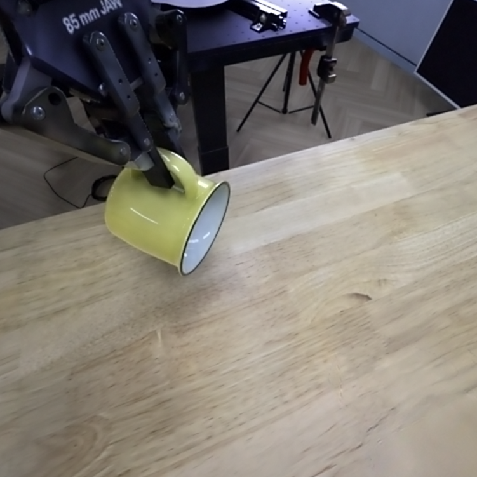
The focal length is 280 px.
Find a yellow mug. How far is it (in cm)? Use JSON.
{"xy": [175, 228], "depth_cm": 22.4}
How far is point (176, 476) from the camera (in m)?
0.219
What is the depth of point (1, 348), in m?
0.273
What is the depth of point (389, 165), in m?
0.428
